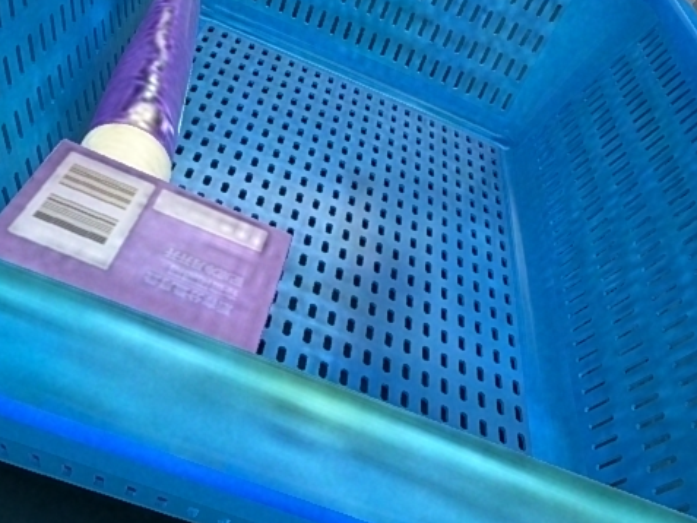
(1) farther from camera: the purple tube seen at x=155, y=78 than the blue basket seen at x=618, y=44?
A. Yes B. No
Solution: B
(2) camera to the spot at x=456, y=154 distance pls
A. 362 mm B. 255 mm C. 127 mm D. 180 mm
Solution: A
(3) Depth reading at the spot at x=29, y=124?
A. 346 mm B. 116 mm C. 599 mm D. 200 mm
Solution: D
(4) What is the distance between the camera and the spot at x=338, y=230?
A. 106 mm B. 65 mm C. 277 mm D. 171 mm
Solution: C
